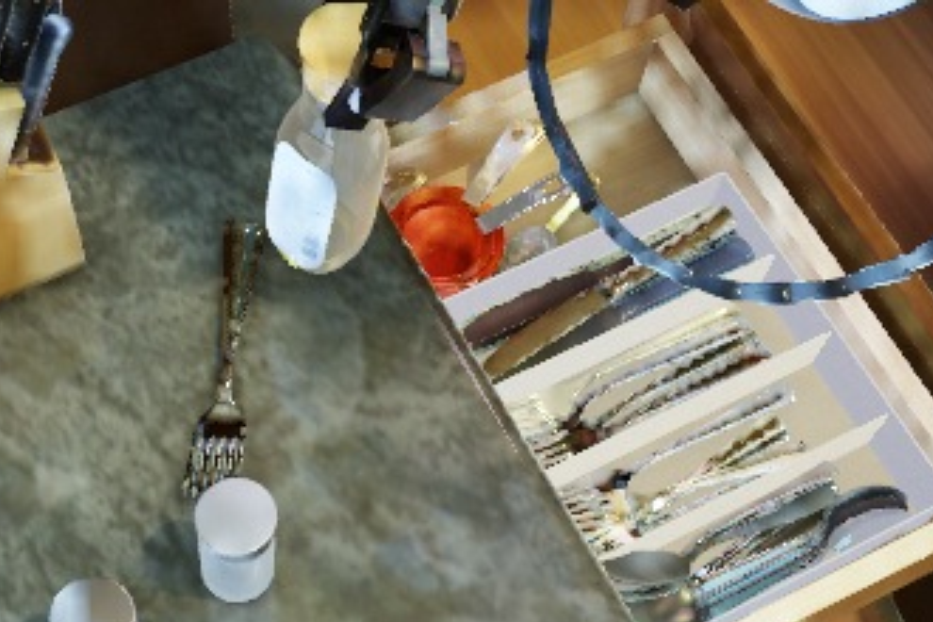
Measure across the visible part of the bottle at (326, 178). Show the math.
Physical size ≈ 6.2 cm
Edge pixels: (271, 166), (381, 191)
Size in pixels = √((381 - 271)² + (191 - 166)²) = 113 px
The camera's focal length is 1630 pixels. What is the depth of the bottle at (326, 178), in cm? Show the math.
Distance from the camera = focal length × physical size / size in pixels = 1630 × 6.2 / 113 = 89.4 cm
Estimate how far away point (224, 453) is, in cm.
95.6
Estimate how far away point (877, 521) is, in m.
1.098
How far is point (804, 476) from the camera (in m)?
1.112
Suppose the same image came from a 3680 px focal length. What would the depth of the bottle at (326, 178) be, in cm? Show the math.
Distance from the camera = focal length × physical size / size in pixels = 3680 × 6.2 / 113 = 201.9 cm
